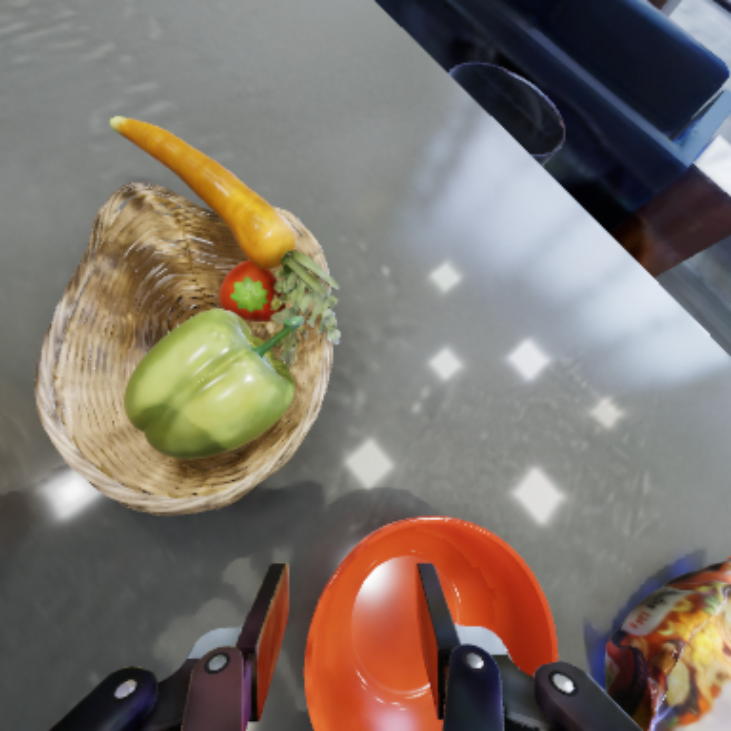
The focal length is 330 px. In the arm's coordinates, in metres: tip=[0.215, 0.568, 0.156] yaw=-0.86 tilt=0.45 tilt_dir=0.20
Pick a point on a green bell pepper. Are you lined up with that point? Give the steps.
Green bell pepper: at (191, 400)
Going straight down, the gripper lands at: (320, 540)
Gap right in the image: about -0.079 m
Gap up in the image: about 0.076 m
Image right, in the arm's axes = (cos(yaw), sin(yaw)) = (cos(-0.86), sin(-0.86)) = (0.652, -0.758)
Image up, in the arm's axes = (-sin(yaw), cos(yaw)) = (0.758, 0.652)
Move = gap right * image right + gap up * image up = -0.079 * (0.652, -0.758) + 0.076 * (0.758, 0.652) = (0.006, 0.109) m
Goal = tip + move = (0.215, 0.568) + (0.006, 0.109) = (0.221, 0.677) m
Distance to move = sqrt(0.006^2 + 0.109^2) = 0.109 m
Lined up (within 0.02 m)? 0.109 >= 0.02, so no
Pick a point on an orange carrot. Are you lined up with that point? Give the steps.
Orange carrot: at (271, 229)
Going straight down, the gripper lands at: (320, 540)
Gap right in the image: about -0.051 m
Gap up in the image: about 0.193 m
Image right, in the arm's axes = (cos(yaw), sin(yaw)) = (cos(-0.86), sin(-0.86)) = (0.652, -0.758)
Image up, in the arm's axes = (-sin(yaw), cos(yaw)) = (0.758, 0.652)
Move = gap right * image right + gap up * image up = -0.051 * (0.652, -0.758) + 0.193 * (0.758, 0.652) = (0.113, 0.164) m
Goal = tip + move = (0.215, 0.568) + (0.113, 0.164) = (0.328, 0.732) m
Distance to move = sqrt(0.113^2 + 0.164^2) = 0.199 m
Lined up (within 0.02 m)? 0.199 >= 0.02, so no
